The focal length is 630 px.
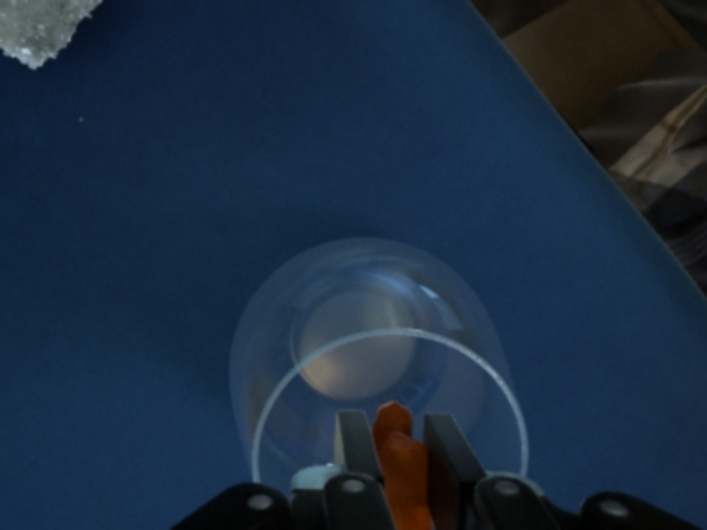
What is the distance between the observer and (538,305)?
0.263 metres

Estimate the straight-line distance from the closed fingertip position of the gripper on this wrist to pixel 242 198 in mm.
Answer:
120

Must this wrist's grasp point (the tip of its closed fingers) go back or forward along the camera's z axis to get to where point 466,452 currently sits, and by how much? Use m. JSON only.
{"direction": "back", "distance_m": 0.024}

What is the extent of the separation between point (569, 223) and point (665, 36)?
1034mm

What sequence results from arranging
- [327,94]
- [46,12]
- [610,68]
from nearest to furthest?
[46,12] → [327,94] → [610,68]

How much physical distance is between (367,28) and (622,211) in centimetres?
12.6

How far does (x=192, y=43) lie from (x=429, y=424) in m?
0.164

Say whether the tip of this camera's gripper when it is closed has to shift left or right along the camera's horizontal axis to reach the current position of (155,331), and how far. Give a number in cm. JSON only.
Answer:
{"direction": "left", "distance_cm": 9.1}

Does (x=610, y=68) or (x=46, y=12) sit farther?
(x=610, y=68)

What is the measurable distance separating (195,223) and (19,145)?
0.073 metres

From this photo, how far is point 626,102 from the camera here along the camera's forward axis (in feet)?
3.489

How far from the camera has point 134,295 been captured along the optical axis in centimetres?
24.7

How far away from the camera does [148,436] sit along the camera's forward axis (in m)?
0.258

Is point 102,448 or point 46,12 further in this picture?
point 102,448

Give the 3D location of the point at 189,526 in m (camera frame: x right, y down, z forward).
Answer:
(-0.028, 0.044, 0.103)

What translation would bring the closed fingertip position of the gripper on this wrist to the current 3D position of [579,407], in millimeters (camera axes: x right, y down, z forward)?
(85, 12, 105)

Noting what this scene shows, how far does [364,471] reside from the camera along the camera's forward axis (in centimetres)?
13.2

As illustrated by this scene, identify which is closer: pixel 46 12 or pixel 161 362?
pixel 46 12

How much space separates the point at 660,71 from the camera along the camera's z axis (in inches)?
43.14

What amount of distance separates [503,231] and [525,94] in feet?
0.177

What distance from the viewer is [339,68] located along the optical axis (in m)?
0.239

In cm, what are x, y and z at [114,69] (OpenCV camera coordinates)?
(-9.0, -7.4, 23.1)

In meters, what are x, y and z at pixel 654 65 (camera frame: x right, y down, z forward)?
(0.517, -0.344, 1.120)

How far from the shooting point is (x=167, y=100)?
0.770 feet

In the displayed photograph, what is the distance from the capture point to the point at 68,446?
0.256 m

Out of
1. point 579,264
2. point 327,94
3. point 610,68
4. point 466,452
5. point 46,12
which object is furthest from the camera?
point 610,68

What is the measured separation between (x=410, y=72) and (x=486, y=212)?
0.062 m
